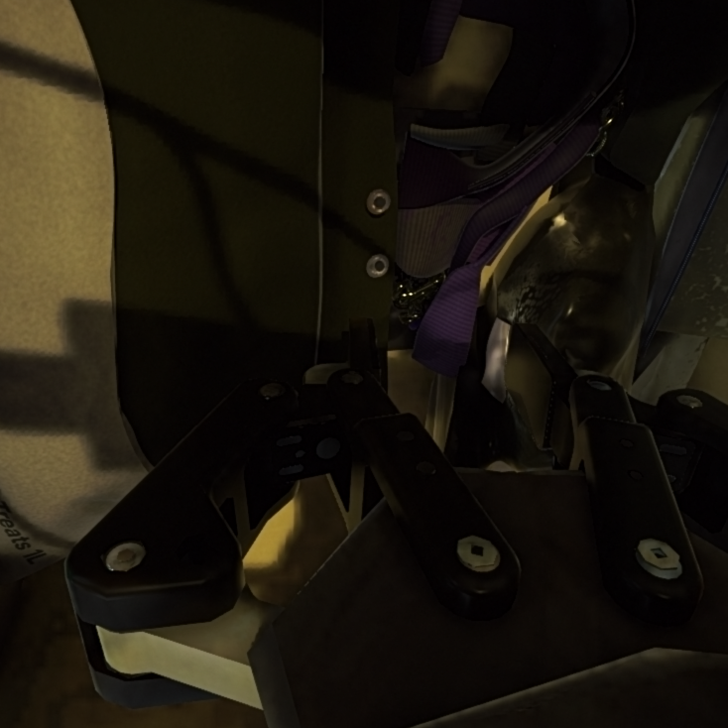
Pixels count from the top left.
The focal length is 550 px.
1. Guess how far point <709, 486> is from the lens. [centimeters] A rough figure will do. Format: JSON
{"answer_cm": 12}
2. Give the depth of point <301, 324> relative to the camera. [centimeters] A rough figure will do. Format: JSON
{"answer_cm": 18}
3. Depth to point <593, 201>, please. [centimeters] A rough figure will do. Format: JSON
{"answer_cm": 22}
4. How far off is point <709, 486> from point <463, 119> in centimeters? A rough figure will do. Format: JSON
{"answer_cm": 16}
